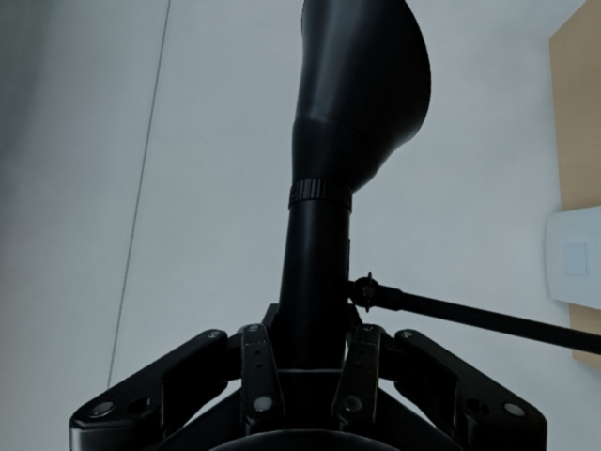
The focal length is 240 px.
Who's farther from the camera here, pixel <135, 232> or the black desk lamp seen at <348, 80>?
Pixel <135, 232>.
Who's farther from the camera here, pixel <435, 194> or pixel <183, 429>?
Pixel <435, 194>.
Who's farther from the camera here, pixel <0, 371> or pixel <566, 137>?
Pixel <0, 371>.
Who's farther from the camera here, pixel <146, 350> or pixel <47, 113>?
Pixel <47, 113>.
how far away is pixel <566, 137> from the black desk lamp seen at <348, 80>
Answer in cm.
95.5 centimeters.
